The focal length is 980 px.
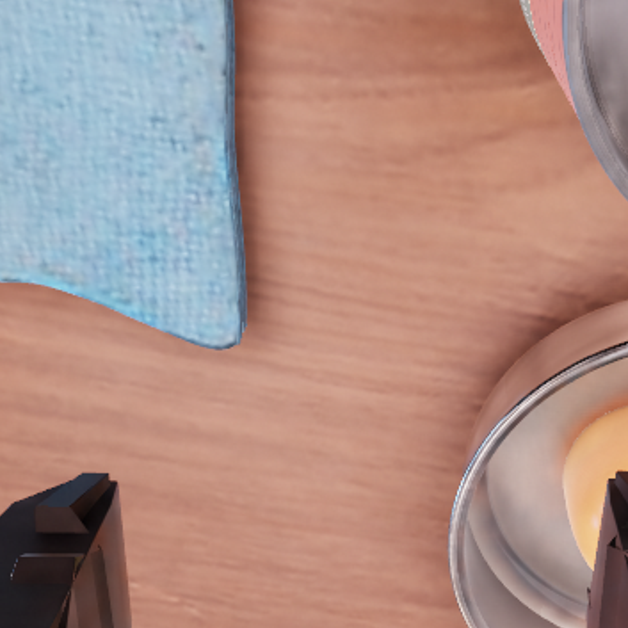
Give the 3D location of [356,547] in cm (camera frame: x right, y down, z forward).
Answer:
(1.0, 5.4, 23.6)

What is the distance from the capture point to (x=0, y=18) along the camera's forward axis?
0.183 meters

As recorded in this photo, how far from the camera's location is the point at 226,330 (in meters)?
0.204

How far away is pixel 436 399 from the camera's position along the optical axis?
217 mm

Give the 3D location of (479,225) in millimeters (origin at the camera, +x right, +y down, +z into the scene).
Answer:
(34, -18, 198)

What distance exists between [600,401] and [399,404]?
0.044 meters

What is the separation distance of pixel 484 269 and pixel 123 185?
75 millimetres

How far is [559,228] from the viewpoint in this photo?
0.196 metres

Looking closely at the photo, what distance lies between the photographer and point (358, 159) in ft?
0.641

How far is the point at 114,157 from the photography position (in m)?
0.192

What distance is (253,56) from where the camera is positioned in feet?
0.620

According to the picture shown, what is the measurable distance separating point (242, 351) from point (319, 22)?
7.3 cm

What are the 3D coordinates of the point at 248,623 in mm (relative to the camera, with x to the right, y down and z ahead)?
(-16, 75, 249)

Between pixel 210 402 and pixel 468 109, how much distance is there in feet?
0.286

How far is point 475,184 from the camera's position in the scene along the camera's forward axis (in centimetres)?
19.4

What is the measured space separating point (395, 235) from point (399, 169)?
1.4 cm

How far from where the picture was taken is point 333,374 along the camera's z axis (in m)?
0.217
